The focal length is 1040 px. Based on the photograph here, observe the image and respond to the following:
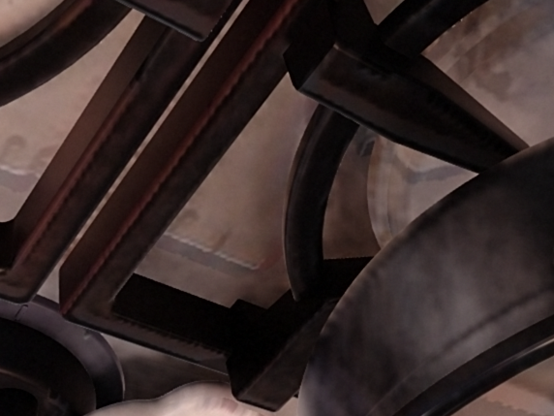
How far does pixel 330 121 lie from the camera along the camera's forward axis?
14.4cm

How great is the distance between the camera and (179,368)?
197mm

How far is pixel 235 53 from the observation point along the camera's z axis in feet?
0.472

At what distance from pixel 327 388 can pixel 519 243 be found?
27 mm

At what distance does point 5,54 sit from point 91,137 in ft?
0.063

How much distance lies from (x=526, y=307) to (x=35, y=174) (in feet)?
0.315

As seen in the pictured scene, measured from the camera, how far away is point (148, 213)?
0.515 feet

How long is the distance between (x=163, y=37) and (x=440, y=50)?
4.2 cm

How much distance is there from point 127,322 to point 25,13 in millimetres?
54

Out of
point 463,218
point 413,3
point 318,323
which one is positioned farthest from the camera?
point 318,323

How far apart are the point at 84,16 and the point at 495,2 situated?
0.190 ft

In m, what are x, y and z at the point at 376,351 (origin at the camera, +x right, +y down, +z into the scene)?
(0.010, 0.014, 0.101)

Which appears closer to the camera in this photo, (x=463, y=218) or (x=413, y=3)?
(x=463, y=218)

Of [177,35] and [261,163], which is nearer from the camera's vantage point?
[177,35]

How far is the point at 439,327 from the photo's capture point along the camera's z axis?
0.095 metres

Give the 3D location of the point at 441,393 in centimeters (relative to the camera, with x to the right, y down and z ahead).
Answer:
(1.4, 1.5, 8.6)

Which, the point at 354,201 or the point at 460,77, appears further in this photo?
the point at 354,201

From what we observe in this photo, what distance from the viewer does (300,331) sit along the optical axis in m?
0.165

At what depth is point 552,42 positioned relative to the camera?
0.485 ft

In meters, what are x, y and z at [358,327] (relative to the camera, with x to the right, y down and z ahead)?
(0.008, 0.012, 0.106)

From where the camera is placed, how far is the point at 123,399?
0.661ft

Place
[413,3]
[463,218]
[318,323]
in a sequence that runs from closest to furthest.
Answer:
[463,218] < [413,3] < [318,323]

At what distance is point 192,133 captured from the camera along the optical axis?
148 millimetres
